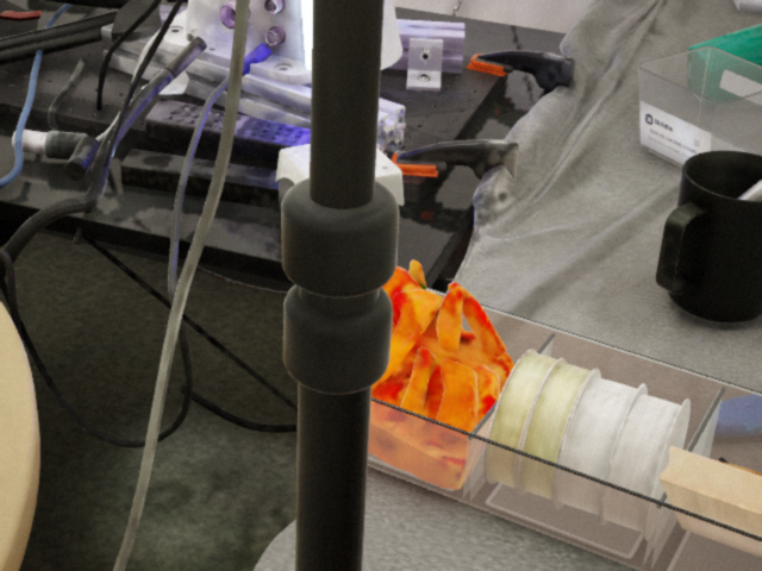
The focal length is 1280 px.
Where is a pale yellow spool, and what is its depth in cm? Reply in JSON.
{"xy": [549, 443], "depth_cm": 70.8}
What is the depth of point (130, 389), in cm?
205.6
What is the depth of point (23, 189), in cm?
107.3
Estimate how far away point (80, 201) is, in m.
1.03
